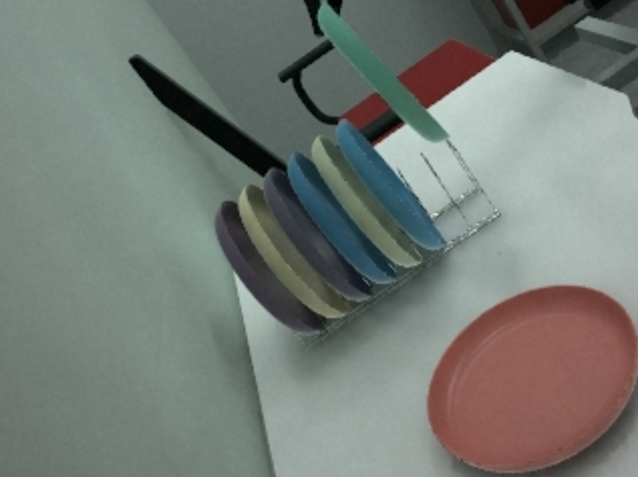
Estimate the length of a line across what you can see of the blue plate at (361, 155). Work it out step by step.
Real size: about 18.3 cm
Opposite edges: (338, 126), (436, 249)
Size in the image = sqrt((436 - 338)^2 + (249 - 126)^2) = 157 px
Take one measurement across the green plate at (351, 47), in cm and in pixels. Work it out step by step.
Real size: about 18.5 cm
Opposite edges: (317, 11), (439, 142)
Size in the image = sqrt((439 - 317)^2 + (142 - 11)^2) = 179 px
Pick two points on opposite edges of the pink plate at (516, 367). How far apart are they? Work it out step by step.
Real size: about 19.7 cm
Opposite edges: (436, 438), (631, 321)
Size in the image = sqrt((631 - 436)^2 + (438 - 321)^2) = 227 px
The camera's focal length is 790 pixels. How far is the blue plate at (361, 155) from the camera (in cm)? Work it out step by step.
Distance = focal length * real size / size in the image = 790 * 18.3 / 157 = 92.1 cm
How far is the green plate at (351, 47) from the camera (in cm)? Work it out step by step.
Distance = focal length * real size / size in the image = 790 * 18.5 / 179 = 81.6 cm
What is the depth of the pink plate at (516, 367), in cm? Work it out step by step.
Distance = focal length * real size / size in the image = 790 * 19.7 / 227 = 68.6 cm
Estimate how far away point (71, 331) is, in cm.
60.2
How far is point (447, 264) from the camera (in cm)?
93.8
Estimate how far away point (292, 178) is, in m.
0.912
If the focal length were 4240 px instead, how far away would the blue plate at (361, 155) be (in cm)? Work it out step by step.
Distance = focal length * real size / size in the image = 4240 * 18.3 / 157 = 494.2 cm
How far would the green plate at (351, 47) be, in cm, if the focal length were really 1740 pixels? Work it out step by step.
Distance = focal length * real size / size in the image = 1740 * 18.5 / 179 = 179.8 cm
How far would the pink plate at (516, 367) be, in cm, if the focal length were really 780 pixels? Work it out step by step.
Distance = focal length * real size / size in the image = 780 * 19.7 / 227 = 67.7 cm
